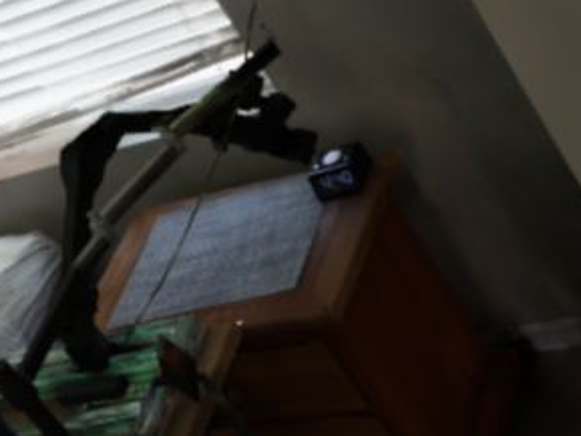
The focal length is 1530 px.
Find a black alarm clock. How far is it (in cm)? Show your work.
Position in the image: (330, 171)
Edge pixels: (310, 181), (373, 163)
Span in pixels = sqrt((373 - 310)^2 + (181 - 163)^2) = 66 px
Actual span ≈ 12.6 cm
Distance from the camera = focal length * actual span / span in pixels = 1530 * 12.6 / 66 = 292.1 cm
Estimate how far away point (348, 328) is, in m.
2.718
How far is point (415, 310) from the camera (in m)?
2.905
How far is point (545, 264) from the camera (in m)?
3.042
